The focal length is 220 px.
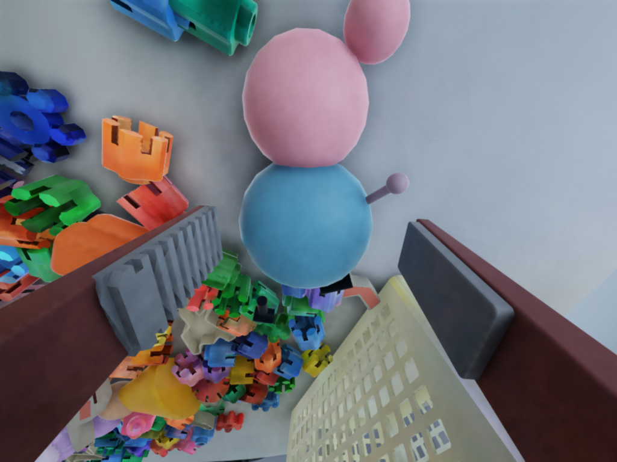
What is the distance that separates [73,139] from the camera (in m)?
0.075

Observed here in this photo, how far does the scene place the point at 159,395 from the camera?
0.422 feet

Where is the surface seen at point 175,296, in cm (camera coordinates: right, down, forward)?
(-3.4, 1.7, 5.6)

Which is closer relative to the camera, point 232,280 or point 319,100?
point 319,100

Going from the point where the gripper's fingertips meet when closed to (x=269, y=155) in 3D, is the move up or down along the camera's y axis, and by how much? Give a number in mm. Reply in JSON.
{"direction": "up", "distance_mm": 25}

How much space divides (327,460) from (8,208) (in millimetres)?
197

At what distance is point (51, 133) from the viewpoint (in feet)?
0.237

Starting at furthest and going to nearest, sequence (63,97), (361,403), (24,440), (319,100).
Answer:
(361,403), (63,97), (319,100), (24,440)

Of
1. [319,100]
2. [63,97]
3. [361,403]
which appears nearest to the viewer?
[319,100]

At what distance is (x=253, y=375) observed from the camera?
153 millimetres

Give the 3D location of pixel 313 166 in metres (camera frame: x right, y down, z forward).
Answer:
(0.002, -0.019, 0.066)

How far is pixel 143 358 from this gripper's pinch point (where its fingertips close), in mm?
127

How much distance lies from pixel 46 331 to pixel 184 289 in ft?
0.091

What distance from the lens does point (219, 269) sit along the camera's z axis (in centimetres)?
10.0

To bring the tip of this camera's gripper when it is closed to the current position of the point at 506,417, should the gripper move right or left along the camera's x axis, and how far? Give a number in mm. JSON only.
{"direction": "right", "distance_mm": 32}

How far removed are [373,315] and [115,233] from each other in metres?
0.137

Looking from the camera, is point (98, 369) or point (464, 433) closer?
point (98, 369)

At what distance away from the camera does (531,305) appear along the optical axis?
0.037m

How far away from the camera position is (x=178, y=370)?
141mm

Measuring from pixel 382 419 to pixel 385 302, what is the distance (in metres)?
0.055

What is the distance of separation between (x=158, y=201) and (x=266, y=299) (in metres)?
0.054

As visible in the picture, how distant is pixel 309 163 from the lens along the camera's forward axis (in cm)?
6.4

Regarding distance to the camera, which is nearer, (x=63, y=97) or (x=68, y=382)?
(x=68, y=382)

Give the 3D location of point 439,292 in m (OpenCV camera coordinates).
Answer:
(0.031, 0.015, 0.053)

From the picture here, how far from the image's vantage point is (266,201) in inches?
2.57

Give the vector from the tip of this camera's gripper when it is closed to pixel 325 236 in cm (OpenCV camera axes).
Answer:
(0.4, -0.1, -1.4)

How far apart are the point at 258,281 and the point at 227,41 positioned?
10.3 centimetres
